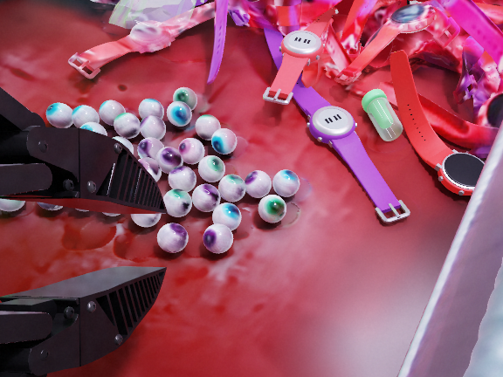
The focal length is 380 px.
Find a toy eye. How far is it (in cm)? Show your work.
Position in the image: (174, 235)
Edges: (161, 248), (183, 226)
Size in the image = √((183 − 161)² + (248 − 226)²) = 31 px
True size ≈ 1.8 cm
Depth = focal length × true size / size in the image = 380 × 1.8 / 31 = 22.1 cm
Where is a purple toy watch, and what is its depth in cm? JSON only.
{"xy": [330, 125], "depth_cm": 29.0}
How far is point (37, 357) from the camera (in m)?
0.104
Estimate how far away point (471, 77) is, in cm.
30.3
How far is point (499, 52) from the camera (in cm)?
29.6
